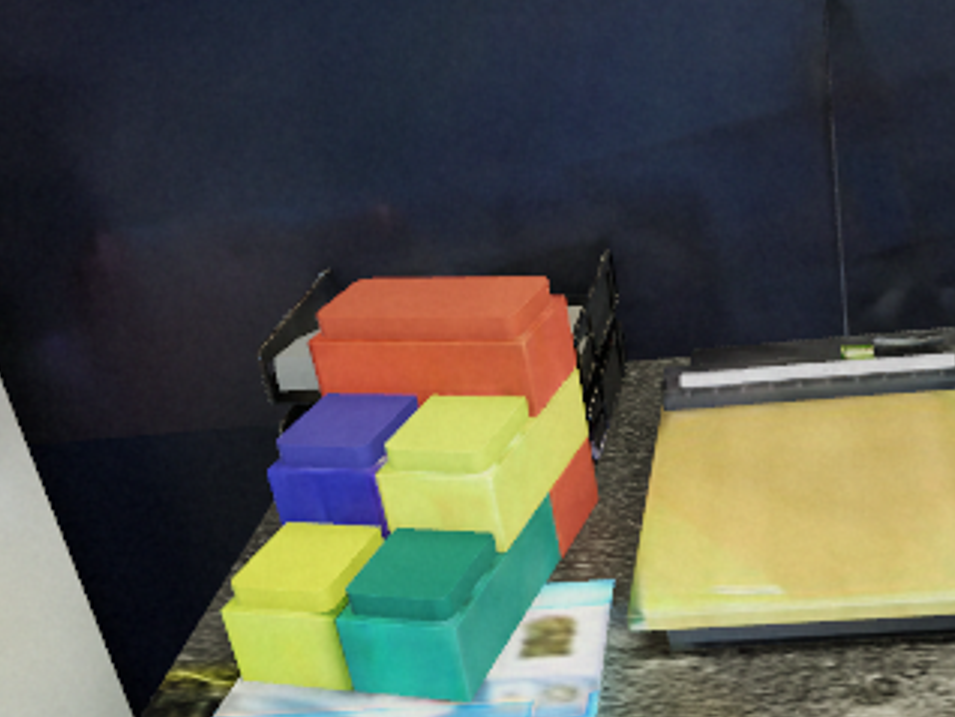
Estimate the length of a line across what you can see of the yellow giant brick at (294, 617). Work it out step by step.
Real span ~ 12.5 cm
Endpoints: (281, 683), (313, 525)
Span in pixels = sqrt((313 - 281)**2 + (683 - 525)**2) = 161 px
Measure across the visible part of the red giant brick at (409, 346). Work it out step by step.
Real span ~ 21.7 cm
Endpoints: (310, 346), (573, 346)
Span in pixels = 573 - 310 = 263 px
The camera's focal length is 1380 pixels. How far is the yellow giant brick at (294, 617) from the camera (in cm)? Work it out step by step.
Depth = focal length * real span / span in pixels = 1380 * 12.5 / 161 = 107.1 cm
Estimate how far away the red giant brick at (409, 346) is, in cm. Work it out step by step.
Depth = focal length * real span / span in pixels = 1380 * 21.7 / 263 = 113.9 cm
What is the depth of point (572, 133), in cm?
137.7
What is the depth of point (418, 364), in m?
1.11
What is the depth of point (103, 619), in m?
1.73
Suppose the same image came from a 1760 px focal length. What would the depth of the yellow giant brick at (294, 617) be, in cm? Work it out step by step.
Depth = focal length * real span / span in pixels = 1760 * 12.5 / 161 = 136.6 cm
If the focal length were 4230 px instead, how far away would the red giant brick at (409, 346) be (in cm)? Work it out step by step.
Depth = focal length * real span / span in pixels = 4230 * 21.7 / 263 = 349.0 cm
